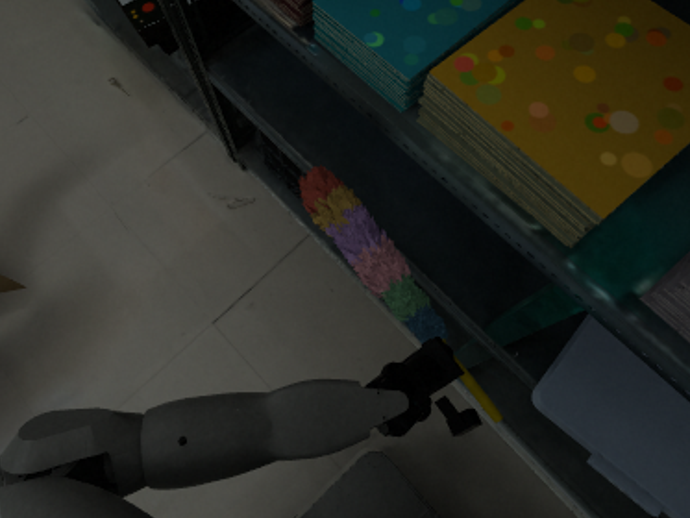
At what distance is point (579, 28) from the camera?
624 millimetres

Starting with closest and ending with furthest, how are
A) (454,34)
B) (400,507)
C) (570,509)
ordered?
1. (454,34)
2. (400,507)
3. (570,509)

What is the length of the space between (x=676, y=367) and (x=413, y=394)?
312mm

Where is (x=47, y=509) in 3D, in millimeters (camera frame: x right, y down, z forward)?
(-287, 240, 443)

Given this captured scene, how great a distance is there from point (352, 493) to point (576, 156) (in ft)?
3.17

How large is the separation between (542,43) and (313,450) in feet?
1.91

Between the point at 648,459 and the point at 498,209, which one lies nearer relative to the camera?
the point at 498,209

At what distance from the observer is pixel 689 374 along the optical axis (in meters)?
0.58

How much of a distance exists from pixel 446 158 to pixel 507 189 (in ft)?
0.30

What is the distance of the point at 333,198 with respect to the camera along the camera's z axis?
2.865ft

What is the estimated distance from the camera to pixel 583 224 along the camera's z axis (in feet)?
1.85

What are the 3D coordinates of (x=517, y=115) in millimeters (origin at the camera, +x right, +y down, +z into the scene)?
(202, -172, 582)

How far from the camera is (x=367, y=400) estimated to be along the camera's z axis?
24.13 inches

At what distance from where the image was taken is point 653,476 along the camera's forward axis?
912mm

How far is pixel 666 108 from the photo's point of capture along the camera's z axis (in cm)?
58.6

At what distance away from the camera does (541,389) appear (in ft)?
3.13

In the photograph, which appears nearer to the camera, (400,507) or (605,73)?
(605,73)
